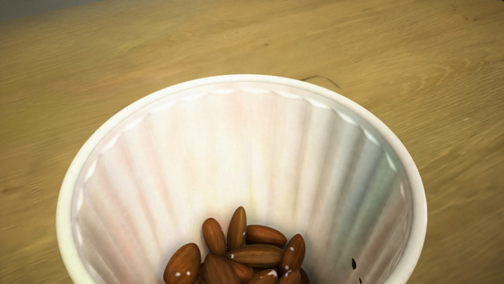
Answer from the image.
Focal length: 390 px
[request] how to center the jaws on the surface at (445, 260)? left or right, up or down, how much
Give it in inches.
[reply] 4.3 inches right, then 1.3 inches down.
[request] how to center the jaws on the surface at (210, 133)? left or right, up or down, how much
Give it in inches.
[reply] 0.5 inches left, then 2.0 inches up.
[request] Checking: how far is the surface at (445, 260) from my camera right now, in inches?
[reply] Approximately 8.4 inches.
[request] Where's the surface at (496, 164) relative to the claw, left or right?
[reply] Right.
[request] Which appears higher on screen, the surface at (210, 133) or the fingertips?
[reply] The surface at (210, 133).
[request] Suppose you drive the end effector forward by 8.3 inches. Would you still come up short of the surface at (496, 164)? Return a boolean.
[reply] False
